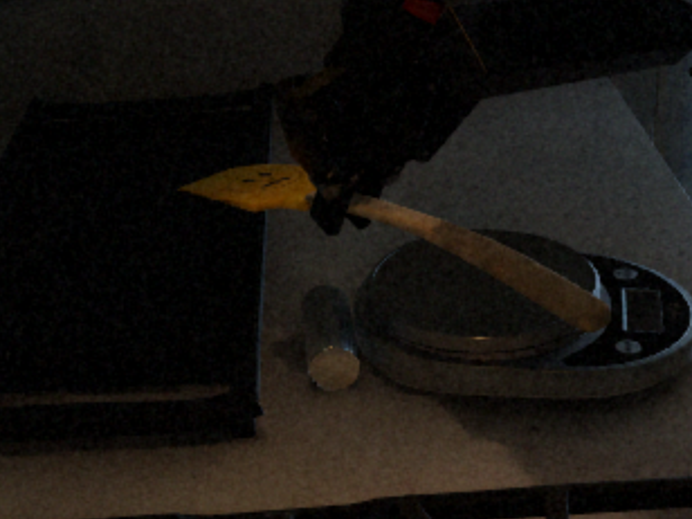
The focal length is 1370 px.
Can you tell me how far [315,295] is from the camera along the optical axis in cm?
86.8

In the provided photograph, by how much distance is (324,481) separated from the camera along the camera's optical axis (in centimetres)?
74.2

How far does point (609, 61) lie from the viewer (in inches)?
24.78

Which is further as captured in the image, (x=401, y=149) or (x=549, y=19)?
(x=401, y=149)

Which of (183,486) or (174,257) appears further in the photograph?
(174,257)

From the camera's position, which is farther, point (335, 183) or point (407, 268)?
point (407, 268)

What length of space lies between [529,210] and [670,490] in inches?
15.55

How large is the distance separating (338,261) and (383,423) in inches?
8.21

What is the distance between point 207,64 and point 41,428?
58.6 cm

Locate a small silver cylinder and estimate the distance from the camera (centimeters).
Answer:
(329,362), 81.6 centimeters

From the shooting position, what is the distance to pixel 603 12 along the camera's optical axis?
63.6cm

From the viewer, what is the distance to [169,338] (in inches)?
33.69

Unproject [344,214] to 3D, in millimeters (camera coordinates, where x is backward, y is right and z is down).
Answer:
(-749, -1, -24)

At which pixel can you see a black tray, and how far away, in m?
(120, 272), 0.939 m

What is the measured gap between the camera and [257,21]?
49.74 inches

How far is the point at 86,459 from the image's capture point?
77.3 cm

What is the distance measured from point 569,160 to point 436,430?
1.288ft

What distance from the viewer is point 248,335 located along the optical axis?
83.5 centimetres

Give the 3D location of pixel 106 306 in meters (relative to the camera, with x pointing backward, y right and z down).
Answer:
(-0.896, -0.158, 0.031)

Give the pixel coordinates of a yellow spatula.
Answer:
[558, 288]
